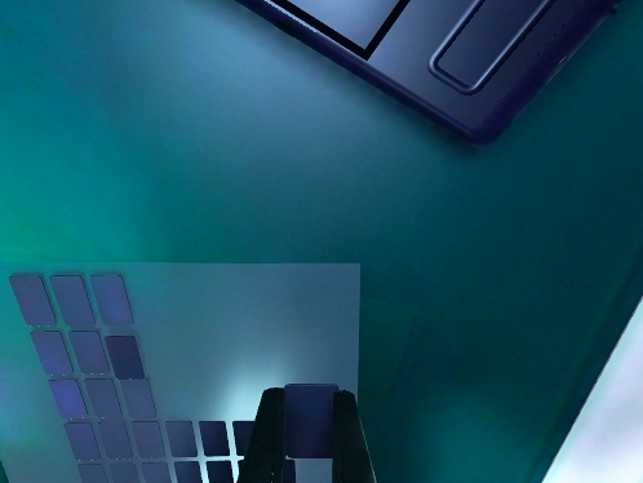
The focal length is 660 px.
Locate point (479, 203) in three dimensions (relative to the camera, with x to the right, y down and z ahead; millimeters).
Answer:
(39, -9, 161)

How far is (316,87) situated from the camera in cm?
14.1

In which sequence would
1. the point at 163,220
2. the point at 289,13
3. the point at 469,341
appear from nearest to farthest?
the point at 289,13
the point at 163,220
the point at 469,341

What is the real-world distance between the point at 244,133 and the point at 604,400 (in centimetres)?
14.2

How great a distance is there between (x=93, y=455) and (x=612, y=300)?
0.167m

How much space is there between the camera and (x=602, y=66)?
139 millimetres

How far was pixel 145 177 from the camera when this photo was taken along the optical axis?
6.09 inches

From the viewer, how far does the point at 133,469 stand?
220 mm

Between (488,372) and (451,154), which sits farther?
(488,372)

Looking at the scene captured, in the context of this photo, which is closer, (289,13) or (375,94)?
(289,13)

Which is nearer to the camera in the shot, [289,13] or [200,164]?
[289,13]

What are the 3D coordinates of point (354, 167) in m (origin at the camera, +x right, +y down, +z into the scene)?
(0.008, -0.017, 0.154)

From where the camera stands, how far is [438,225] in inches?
6.48

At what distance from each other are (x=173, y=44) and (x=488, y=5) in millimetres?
63

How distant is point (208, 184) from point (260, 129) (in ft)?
0.064

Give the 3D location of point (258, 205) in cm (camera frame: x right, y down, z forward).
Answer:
(-1.5, -0.9, 16.0)

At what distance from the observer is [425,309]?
18.2 centimetres

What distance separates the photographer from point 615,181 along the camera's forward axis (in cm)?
15.7

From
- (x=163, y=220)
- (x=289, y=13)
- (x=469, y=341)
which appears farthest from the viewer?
(x=469, y=341)

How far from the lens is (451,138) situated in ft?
0.490

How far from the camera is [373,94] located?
142mm

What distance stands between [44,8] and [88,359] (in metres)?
0.101

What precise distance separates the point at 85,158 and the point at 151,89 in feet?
0.081
